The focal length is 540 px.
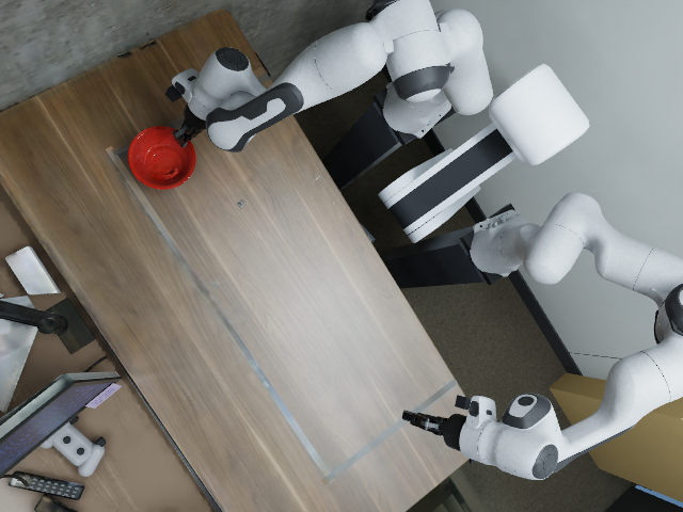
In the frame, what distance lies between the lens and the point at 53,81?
1.376 meters

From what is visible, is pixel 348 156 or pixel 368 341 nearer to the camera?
pixel 368 341

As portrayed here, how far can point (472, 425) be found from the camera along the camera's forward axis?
3.667 feet

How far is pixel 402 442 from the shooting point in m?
1.544

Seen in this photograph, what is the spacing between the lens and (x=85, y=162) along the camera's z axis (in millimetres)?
1386

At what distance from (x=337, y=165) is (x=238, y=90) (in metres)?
0.991

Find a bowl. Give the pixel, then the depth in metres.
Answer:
(156, 158), 1.406 metres

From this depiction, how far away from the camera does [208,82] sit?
115.3 centimetres

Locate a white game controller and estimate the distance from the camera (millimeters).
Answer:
(86,453), 1342 millimeters

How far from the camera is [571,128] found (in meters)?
1.319

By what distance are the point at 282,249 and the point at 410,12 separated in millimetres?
740

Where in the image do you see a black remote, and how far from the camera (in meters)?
(58, 488), 1.336 meters

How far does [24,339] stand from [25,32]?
0.732 meters

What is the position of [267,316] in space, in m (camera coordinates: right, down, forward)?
(-0.203, 0.165, 1.474)

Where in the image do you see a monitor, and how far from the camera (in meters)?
(26, 419), 0.962 meters

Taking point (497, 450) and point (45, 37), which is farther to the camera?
point (45, 37)

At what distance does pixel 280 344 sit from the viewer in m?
1.477

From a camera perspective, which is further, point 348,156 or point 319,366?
point 348,156

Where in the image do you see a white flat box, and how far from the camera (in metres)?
(24, 259), 1.348 metres

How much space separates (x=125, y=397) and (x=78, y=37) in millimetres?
897

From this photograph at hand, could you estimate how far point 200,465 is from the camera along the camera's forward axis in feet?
4.578

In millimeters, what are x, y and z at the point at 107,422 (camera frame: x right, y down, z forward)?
(-608, 433, 1397)
